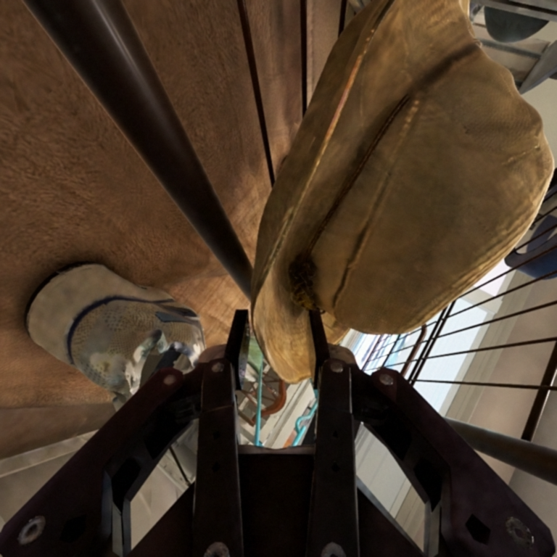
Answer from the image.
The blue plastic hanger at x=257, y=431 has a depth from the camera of 15.8 inches.
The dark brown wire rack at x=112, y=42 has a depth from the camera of 1.8 inches.
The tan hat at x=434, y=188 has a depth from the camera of 5.2 inches.
